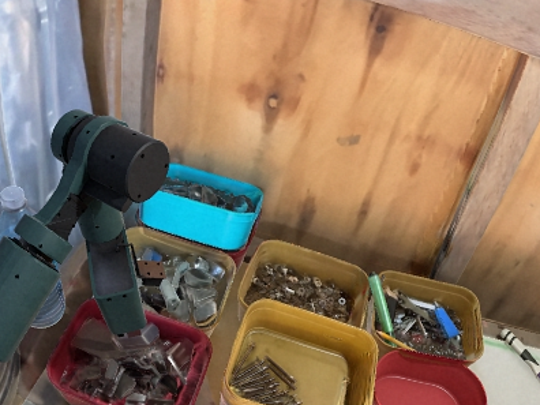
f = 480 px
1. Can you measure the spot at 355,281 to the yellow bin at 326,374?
roughly 0.193 m
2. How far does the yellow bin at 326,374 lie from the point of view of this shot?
roughly 0.678 m
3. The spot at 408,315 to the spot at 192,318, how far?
roughly 0.369 m
